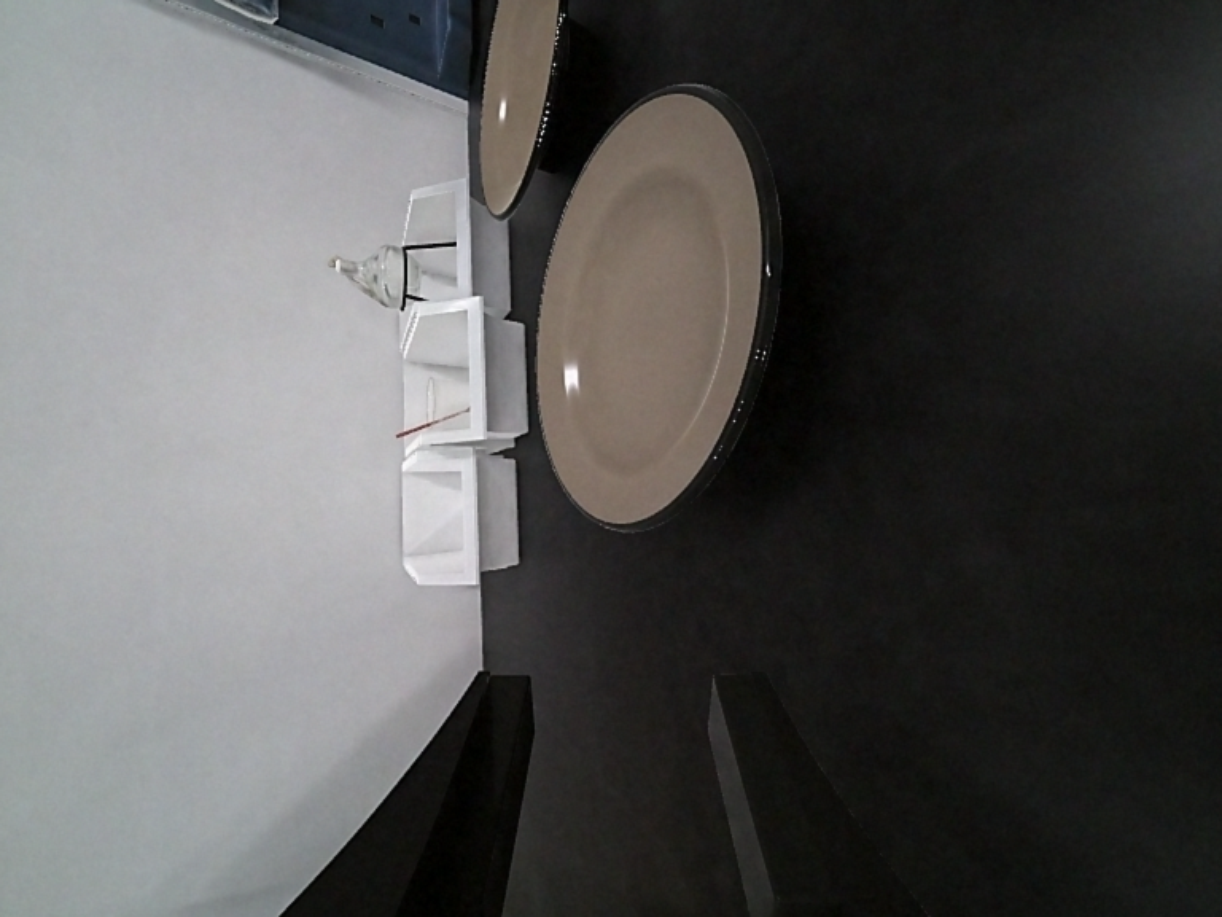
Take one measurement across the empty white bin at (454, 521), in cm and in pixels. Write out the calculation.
Physical span ≈ 15.8 cm
Edge pixels: (460, 447), (460, 584)
Span in pixels = 584 - 447 = 137 px
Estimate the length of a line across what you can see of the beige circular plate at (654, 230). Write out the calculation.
Physical span ≈ 21.0 cm
Edge pixels: (614, 529), (703, 85)
Span in pixels = sqrt((703 - 614)^2 + (529 - 85)^2) = 453 px
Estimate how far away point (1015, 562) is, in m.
0.138
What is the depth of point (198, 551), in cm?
55.5
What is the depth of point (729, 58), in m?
0.241
